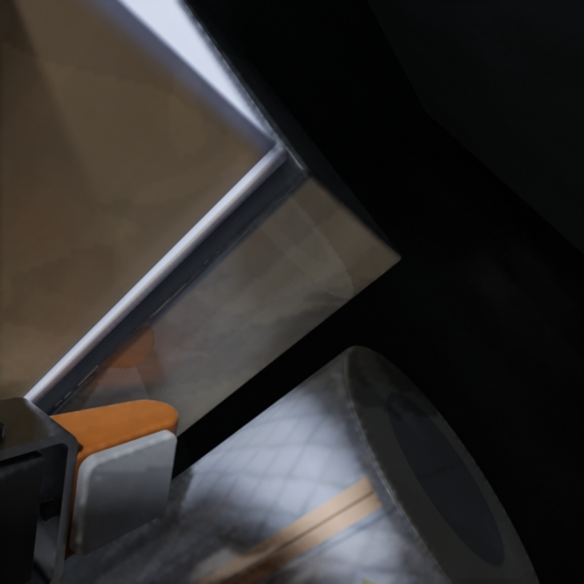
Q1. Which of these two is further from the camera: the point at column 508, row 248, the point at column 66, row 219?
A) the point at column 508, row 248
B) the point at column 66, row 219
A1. A

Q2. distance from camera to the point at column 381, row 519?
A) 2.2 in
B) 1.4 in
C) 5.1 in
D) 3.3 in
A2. D

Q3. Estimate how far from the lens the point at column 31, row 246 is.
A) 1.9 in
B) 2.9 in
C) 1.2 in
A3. B

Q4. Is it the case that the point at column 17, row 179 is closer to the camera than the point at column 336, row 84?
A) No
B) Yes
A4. B

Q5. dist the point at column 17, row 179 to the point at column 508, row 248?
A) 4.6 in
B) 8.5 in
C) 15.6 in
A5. B

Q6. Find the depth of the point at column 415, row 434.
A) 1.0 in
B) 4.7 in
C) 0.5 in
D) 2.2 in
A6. B

